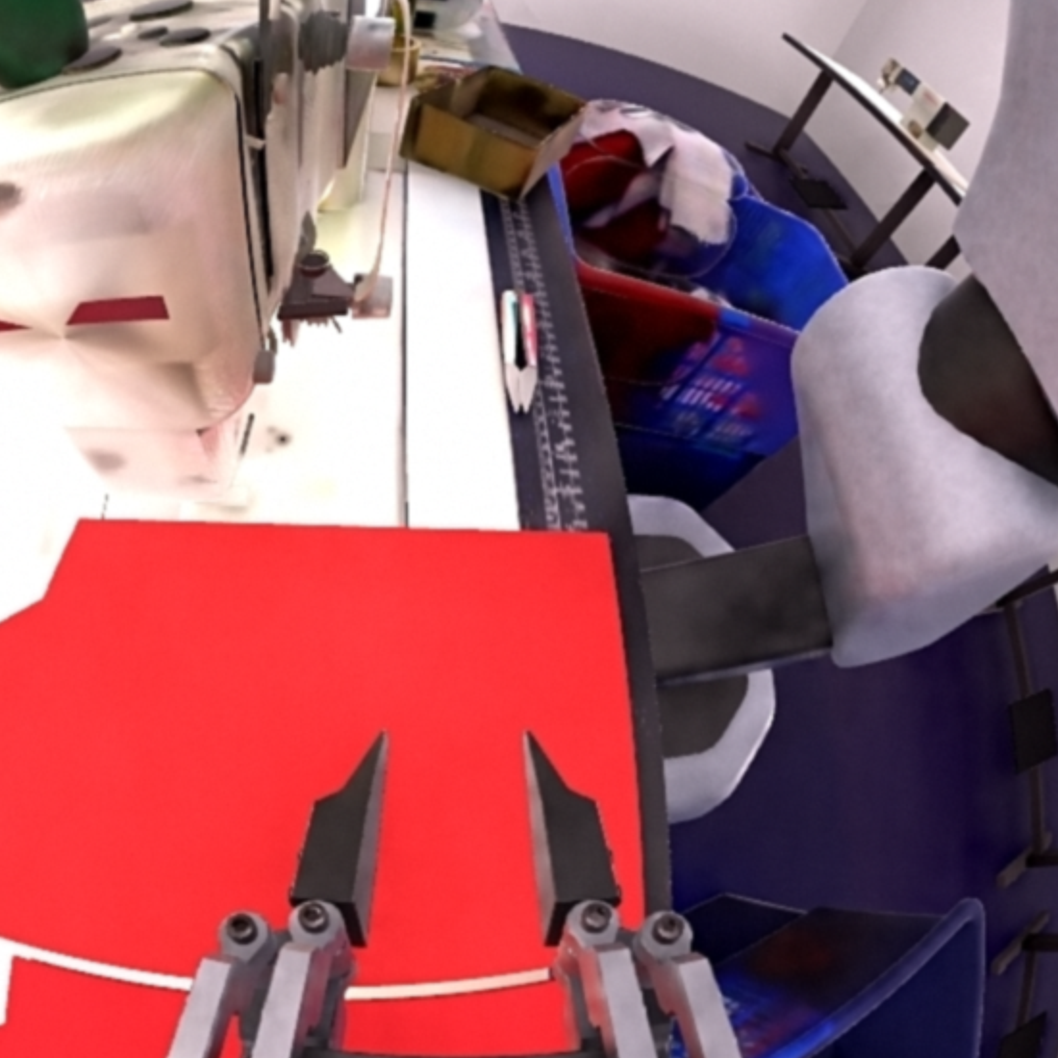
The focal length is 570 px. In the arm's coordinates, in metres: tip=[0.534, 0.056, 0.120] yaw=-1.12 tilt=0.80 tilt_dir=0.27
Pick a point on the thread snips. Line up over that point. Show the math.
Thread snips: pixel (512, 377)
Where the gripper would land: (413, 744)
Gap right in the picture: about 0.053 m
Gap up in the picture: about 0.209 m
Picture right, in the arm's axes = (cos(yaw), sin(yaw)) = (cos(-1.12), sin(-1.12)) = (0.436, -0.900)
Picture up, in the arm's axes = (-sin(yaw), cos(yaw)) = (0.900, 0.436)
Move = gap right * picture right + gap up * picture up = 0.053 * (0.436, -0.900) + 0.209 * (0.900, 0.436) = (0.211, 0.043) m
Target = tip + move = (0.534, 0.056) + (0.211, 0.043) = (0.745, 0.099) m
Distance to move = sqrt(0.211^2 + 0.043^2) = 0.215 m
Lined up before moving (within 0.02 m)? 0.215 >= 0.02, so no
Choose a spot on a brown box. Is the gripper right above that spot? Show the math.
Brown box: pixel (451, 124)
Where the gripper would land: (413, 744)
Gap right in the picture: about 0.006 m
Gap up in the picture: about 0.438 m
Picture right, in the arm's axes = (cos(yaw), sin(yaw)) = (cos(-1.12), sin(-1.12)) = (0.436, -0.900)
Picture up, in the arm's axes = (-sin(yaw), cos(yaw)) = (0.900, 0.436)
Move = gap right * picture right + gap up * picture up = 0.006 * (0.436, -0.900) + 0.438 * (0.900, 0.436) = (0.397, 0.186) m
Target = tip + move = (0.534, 0.056) + (0.397, 0.186) = (0.931, 0.242) m
Distance to move = sqrt(0.397^2 + 0.186^2) = 0.438 m
Lined up (within 0.02 m)? 0.438 >= 0.02, so no
